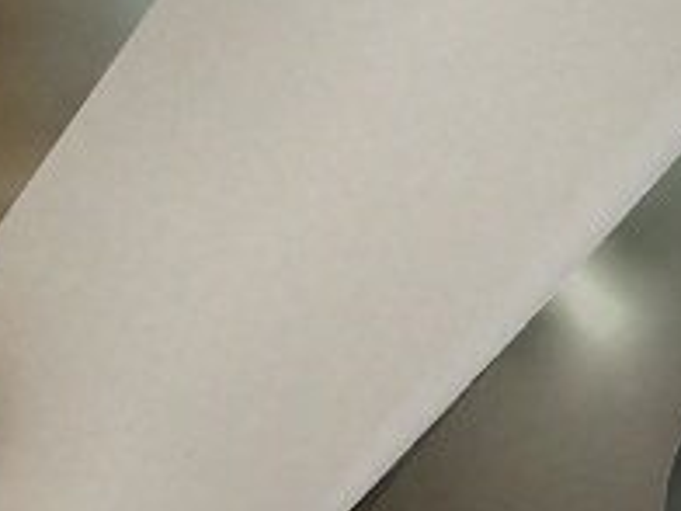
[INFO] nearer to lens (the point at 203,130 / the point at 658,391): The point at 203,130.
[INFO] nearer to lens (the point at 616,418 / the point at 342,206): The point at 342,206.
[INFO] nearer to lens (the point at 564,411 / the point at 425,370): The point at 425,370.
